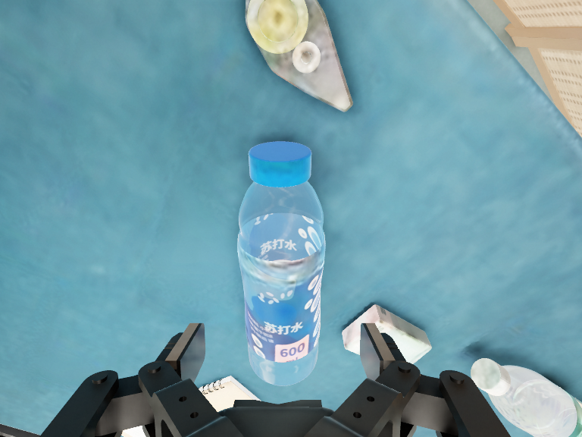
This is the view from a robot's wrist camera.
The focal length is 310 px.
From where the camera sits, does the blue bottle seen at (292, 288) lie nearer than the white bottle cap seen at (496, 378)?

yes

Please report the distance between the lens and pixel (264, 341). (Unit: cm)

about 25.6 centimetres

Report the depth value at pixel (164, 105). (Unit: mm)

about 222 millimetres

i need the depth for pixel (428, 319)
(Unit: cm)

about 33.8 centimetres

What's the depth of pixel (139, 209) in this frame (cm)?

about 26.6 centimetres

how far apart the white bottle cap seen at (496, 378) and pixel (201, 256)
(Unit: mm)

about 323 millimetres

